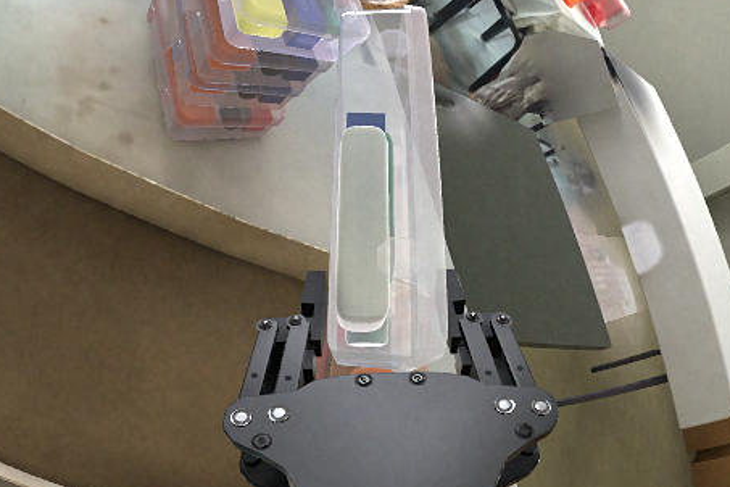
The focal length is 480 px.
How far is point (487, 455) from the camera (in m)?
0.102
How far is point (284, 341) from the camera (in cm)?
15.1
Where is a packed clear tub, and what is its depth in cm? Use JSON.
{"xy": [390, 215], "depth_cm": 16.9}
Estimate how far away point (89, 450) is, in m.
0.244
